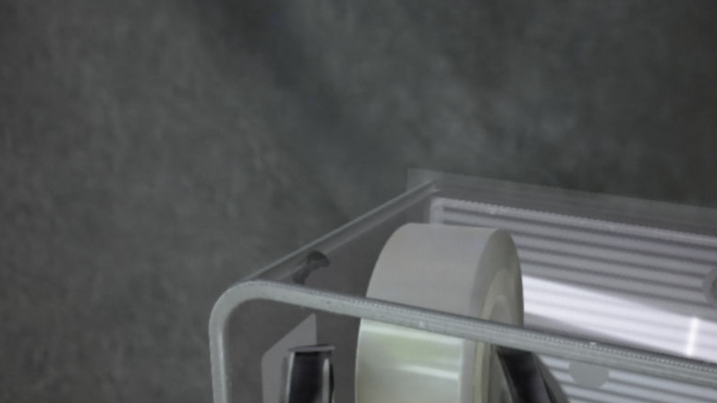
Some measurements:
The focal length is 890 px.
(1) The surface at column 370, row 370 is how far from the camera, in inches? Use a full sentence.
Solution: The surface at column 370, row 370 has a depth from the camera of 6.3 inches.
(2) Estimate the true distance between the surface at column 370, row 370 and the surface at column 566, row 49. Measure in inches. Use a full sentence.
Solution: The surface at column 370, row 370 and the surface at column 566, row 49 sit about 3.0 inches from each other.
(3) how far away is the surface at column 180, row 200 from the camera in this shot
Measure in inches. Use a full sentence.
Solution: The distance from the camera to the surface at column 180, row 200 is 8.8 inches.
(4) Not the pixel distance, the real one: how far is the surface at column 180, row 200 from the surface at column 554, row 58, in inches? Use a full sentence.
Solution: The distance of the surface at column 180, row 200 from the surface at column 554, row 58 is about 3.9 inches.
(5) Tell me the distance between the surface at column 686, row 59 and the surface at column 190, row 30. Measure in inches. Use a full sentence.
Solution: The actual distance between the surface at column 686, row 59 and the surface at column 190, row 30 is close to 4.2 inches.
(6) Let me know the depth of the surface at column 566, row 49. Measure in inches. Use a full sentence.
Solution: The distance between the lens and the surface at column 566, row 49 is 7.2 inches.
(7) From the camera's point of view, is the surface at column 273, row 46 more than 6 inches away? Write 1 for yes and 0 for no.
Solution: 1
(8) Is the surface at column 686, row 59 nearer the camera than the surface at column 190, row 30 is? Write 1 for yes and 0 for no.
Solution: 1
